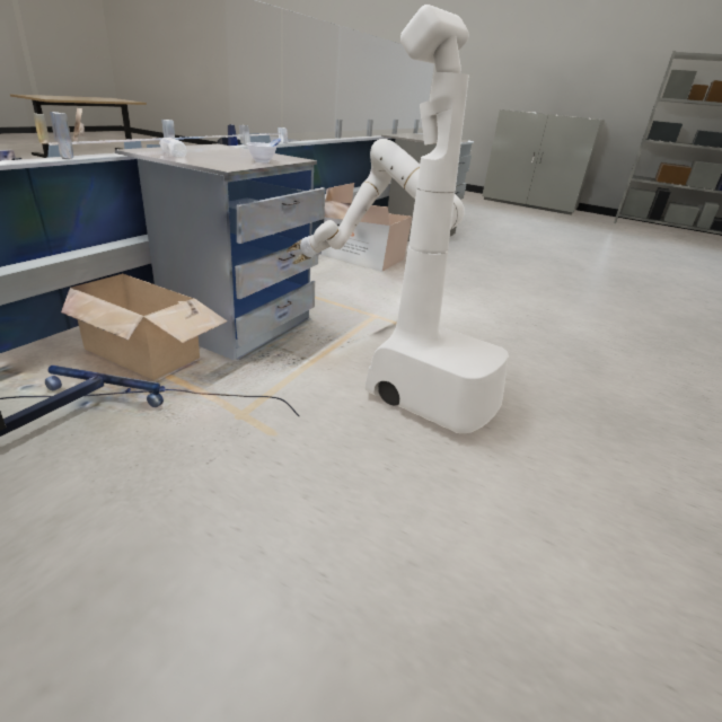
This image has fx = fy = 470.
(1) How far off is the point at (404, 315) from whoever took this picture? No need to be exact.
Solution: 1.9 m
(2) Measure the brown cardboard box @ (153, 326) to the point at (449, 157), straight line. No need to be exact.
Solution: 1.3 m
(3) What's the range from the camera to the brown cardboard box @ (153, 326)? No need to be exact.
Solution: 1.9 m
(4) Does the point at (134, 169) fall at a range of less than 3 m from the camera? Write 1 for yes and 0 for no.
Solution: 1
(5) I'm trying to tell which is farther from the camera, the point at (437, 361) or the point at (112, 232).
Solution: the point at (112, 232)
